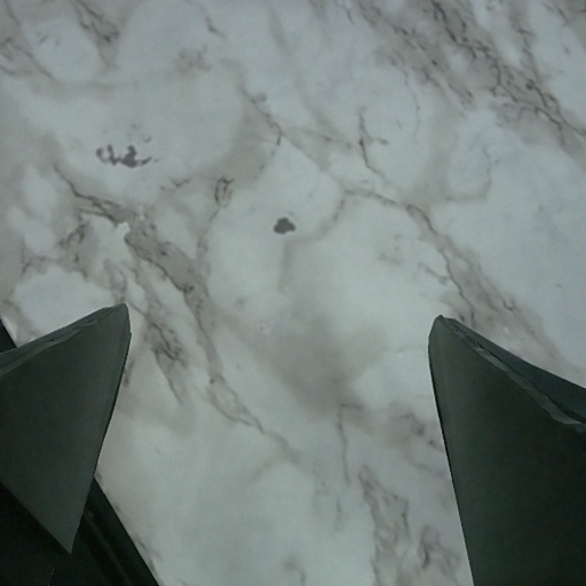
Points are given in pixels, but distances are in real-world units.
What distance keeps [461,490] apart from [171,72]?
21.6 cm

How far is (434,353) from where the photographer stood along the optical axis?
143mm

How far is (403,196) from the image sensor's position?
24.5 cm

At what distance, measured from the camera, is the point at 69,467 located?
114 millimetres

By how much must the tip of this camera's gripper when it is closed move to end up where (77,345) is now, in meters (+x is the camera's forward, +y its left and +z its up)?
(-0.026, 0.043, -0.008)

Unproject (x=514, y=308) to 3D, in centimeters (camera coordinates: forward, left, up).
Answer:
(24.6, -10.4, -0.7)

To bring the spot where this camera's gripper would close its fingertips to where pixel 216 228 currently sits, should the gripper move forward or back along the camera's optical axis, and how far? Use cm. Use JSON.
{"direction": "forward", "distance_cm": 10.7}

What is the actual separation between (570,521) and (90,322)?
104mm

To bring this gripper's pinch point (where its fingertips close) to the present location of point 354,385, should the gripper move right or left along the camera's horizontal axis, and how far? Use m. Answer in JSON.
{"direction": "right", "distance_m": 0.033}

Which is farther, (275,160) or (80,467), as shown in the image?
(275,160)

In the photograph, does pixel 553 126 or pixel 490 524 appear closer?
pixel 490 524

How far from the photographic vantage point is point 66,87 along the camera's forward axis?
0.246m

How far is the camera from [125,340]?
0.146 m

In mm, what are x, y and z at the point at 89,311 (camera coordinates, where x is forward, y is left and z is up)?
(250, 97, -9)

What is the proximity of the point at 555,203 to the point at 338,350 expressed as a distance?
0.401ft

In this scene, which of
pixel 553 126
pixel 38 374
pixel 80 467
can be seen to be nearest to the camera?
pixel 38 374

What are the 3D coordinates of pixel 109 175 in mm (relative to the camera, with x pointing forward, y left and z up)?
(248, 87, 55)

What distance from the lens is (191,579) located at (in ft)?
0.834

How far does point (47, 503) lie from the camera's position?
0.345ft

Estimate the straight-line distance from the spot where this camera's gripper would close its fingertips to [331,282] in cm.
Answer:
11.0

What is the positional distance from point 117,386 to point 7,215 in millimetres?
153

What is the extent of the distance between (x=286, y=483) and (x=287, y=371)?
0.178 ft

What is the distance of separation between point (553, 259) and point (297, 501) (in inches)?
6.56

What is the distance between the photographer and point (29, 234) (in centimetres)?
24.9

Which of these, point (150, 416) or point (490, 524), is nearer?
point (490, 524)

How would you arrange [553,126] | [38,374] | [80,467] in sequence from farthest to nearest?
1. [553,126]
2. [80,467]
3. [38,374]

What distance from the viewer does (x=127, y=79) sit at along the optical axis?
0.806 ft
